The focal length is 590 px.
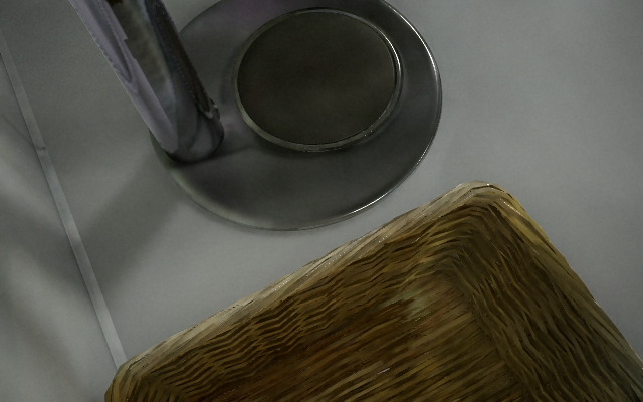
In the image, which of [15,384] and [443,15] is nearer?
[15,384]

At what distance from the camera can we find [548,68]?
1.426 ft

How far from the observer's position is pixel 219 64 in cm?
45.6

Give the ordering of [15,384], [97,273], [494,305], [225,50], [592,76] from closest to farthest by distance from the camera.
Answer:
1. [15,384]
2. [494,305]
3. [97,273]
4. [592,76]
5. [225,50]

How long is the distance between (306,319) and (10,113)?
0.258 m

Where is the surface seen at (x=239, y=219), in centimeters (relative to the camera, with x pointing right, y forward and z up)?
(-5.5, 39.7, -1.3)

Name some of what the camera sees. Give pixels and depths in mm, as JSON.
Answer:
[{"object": "round metal plate", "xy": [331, 103], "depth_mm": 424}]

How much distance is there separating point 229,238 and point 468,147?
0.178 meters

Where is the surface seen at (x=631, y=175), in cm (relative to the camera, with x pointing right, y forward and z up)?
(20.8, 39.5, 1.7)

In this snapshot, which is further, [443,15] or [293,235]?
[443,15]

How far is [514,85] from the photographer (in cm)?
43.1

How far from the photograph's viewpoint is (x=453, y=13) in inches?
18.20

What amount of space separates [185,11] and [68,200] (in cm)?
18.2

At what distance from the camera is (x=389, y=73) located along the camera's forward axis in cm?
43.2

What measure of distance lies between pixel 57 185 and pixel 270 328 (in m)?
0.202

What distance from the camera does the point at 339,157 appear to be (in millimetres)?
415

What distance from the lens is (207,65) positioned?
45.6 centimetres

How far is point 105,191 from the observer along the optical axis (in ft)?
1.372
